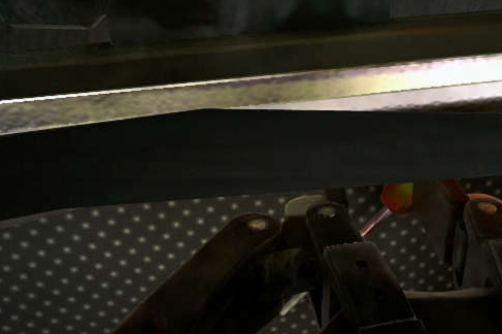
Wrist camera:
| left or right from the jaws to point (110, 262) | left |
| point (103, 327) sideways correction | 4.6 inches to the left |
| distance from fingertips to point (369, 29) | 2.2 inches |
| end effector advance needed to reach point (103, 327) | 0.4 inches |
